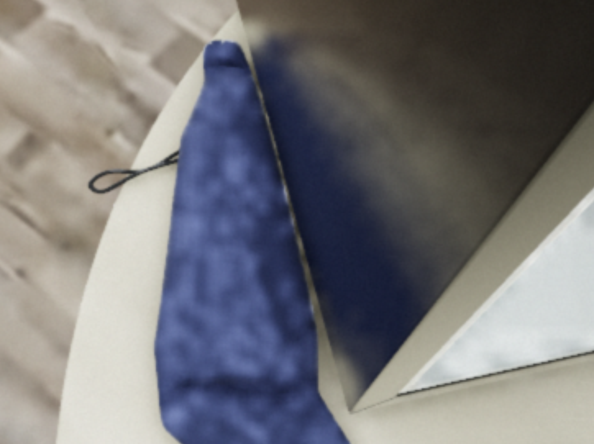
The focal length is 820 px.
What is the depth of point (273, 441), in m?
0.41
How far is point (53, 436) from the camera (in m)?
1.14
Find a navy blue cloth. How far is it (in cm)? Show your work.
Position in the image: (215, 258)
Edges: (156, 329), (308, 288)
Apparent span = √((308 - 156)² + (329 - 288)²) = 157 px
Physical span ≈ 8.5 cm
Distance = focal length · physical span / apparent span = 820 · 8.5 / 157 = 44.4 cm
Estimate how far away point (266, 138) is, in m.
0.48
